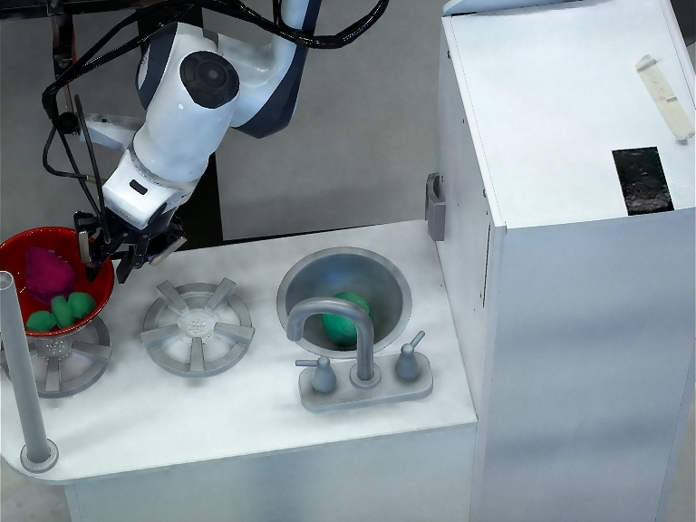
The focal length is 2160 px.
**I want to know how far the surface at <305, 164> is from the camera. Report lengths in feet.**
Approximately 10.8 feet

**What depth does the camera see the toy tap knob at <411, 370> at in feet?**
Approximately 8.3 feet

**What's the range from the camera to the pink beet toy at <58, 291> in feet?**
Approximately 8.4 feet

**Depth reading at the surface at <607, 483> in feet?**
Approximately 8.8 feet

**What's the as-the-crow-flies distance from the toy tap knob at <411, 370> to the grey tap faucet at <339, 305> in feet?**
Approximately 0.5 feet

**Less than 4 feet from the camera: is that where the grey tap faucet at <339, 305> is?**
No

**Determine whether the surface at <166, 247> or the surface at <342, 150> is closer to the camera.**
The surface at <166, 247>

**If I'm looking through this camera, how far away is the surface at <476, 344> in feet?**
Approximately 8.1 feet

